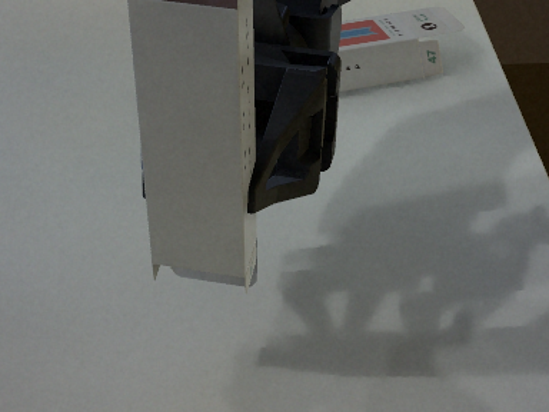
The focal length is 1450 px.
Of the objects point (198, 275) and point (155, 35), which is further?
point (198, 275)

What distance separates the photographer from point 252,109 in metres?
0.66

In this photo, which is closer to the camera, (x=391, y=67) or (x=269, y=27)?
(x=269, y=27)

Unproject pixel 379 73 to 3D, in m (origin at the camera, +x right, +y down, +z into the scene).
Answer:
(0.075, -0.095, 1.040)

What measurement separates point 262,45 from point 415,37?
0.32m

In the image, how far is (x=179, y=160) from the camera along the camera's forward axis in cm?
66.1

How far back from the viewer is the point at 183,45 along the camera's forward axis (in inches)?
24.12

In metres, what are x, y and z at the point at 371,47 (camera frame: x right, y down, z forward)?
(0.069, -0.113, 1.037)

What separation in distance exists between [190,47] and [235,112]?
38mm

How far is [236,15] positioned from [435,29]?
0.48 metres

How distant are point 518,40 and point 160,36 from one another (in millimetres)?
1415

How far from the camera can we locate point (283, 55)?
2.437 feet

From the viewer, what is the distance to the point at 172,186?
26.54 inches

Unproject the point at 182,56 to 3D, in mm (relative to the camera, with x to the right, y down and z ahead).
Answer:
(-39, -64, 617)

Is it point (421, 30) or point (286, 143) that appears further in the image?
point (421, 30)

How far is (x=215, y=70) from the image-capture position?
2.031 ft

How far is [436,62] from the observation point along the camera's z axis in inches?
41.39

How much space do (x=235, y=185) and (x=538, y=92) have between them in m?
1.32

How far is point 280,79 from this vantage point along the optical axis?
73.0 cm

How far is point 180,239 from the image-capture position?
0.70m

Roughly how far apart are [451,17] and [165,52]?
496 millimetres

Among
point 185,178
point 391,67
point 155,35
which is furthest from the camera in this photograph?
point 391,67

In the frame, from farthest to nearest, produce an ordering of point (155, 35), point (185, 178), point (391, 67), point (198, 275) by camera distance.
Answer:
point (391, 67) → point (198, 275) → point (185, 178) → point (155, 35)
